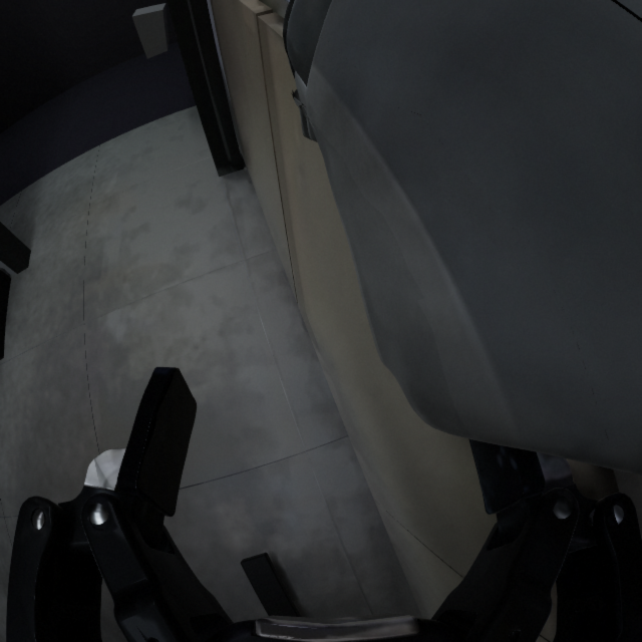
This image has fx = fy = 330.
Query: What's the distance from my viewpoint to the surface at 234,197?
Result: Roughly 110.6 cm from the viewpoint.
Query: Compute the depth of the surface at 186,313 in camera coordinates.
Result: It's about 93.1 cm away.
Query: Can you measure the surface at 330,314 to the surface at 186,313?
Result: It comes to 66.3 cm.
